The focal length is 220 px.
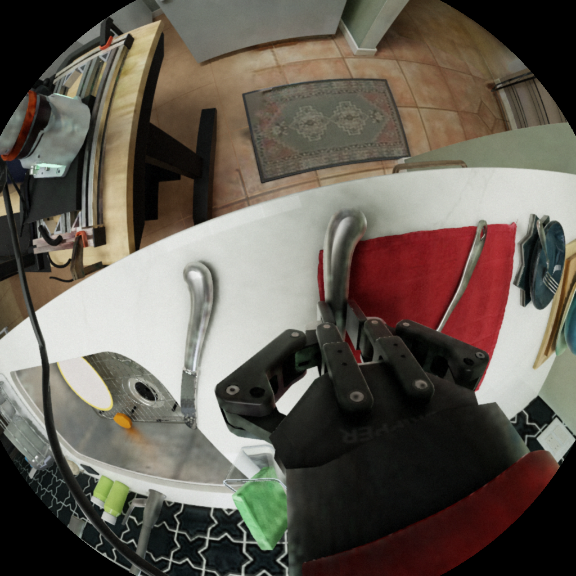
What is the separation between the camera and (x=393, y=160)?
0.941 meters

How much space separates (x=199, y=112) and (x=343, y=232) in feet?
3.927

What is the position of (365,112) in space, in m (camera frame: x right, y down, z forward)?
(0.393, -0.893, 0.847)

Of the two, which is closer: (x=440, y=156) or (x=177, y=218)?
(x=440, y=156)

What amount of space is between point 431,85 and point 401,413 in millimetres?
1665

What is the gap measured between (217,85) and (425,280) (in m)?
1.288

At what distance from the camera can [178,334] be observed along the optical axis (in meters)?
0.195

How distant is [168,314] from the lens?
0.616 feet

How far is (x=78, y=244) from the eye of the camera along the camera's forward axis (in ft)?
0.952

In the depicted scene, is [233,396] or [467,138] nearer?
[233,396]

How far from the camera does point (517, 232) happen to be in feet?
0.553

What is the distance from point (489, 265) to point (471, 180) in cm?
9.7

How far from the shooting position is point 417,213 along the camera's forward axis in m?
0.164

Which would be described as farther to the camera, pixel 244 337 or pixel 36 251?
pixel 36 251

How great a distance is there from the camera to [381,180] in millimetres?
155

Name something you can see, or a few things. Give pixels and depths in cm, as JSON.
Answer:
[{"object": "sink rack", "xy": [160, 420], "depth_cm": 54.6}, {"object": "silver knife", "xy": [339, 255], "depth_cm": 14.1}, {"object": "white plate", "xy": [91, 380], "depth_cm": 48.5}, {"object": "silver spoon", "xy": [469, 269], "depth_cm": 17.3}]

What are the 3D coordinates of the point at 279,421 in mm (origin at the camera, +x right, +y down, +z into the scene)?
(-3, 49, 72)

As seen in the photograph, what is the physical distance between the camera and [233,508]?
1.291 ft
